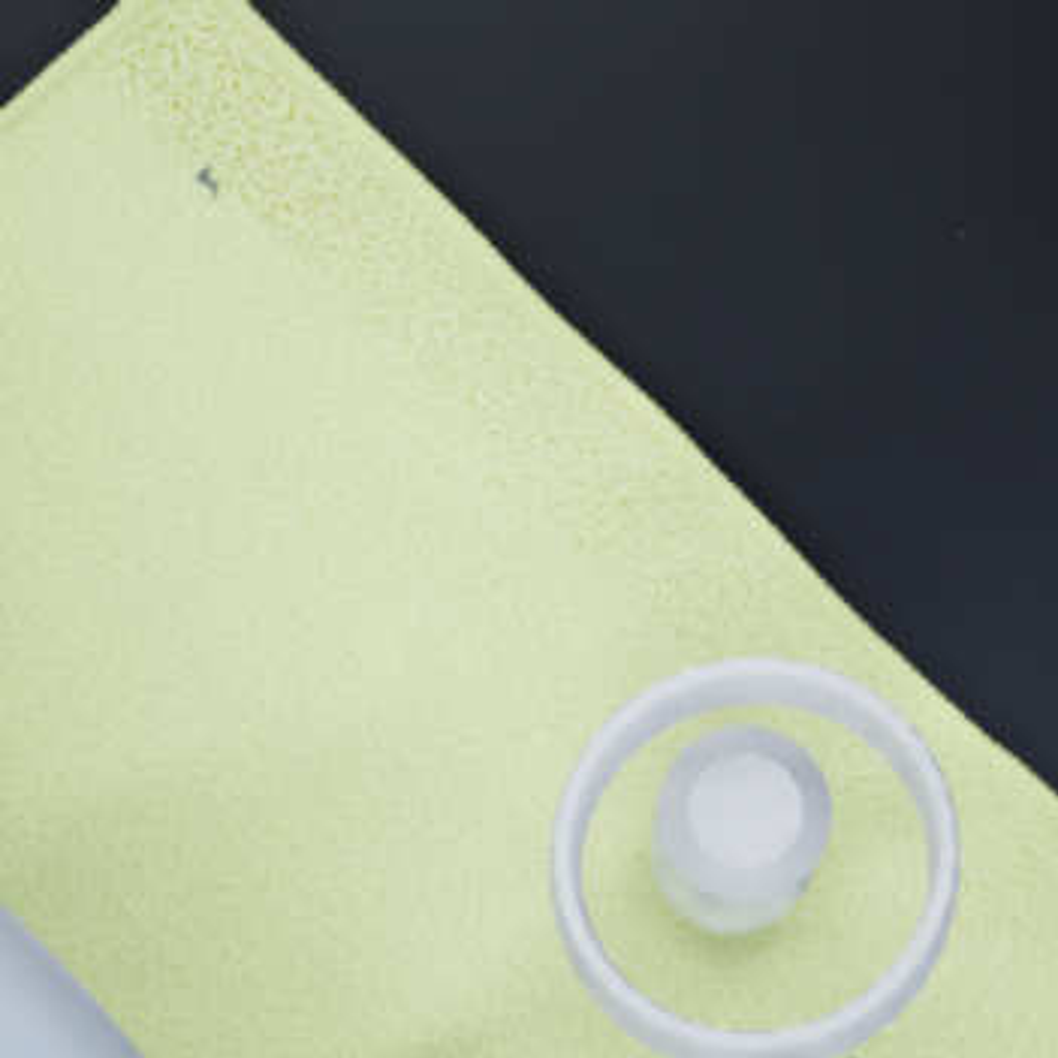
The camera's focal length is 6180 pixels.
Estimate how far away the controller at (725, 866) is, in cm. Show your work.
Real size ≈ 8.1 cm
Opposite edges: (548, 866), (957, 866)
Size in pixels = 957 − 548 = 409 px
Distance from the camera = focal length × real size ÷ size in pixels = 6180 × 8.1 ÷ 409 = 122.4 cm
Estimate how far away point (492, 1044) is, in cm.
135.1
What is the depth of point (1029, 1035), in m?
1.358
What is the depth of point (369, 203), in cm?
141.7
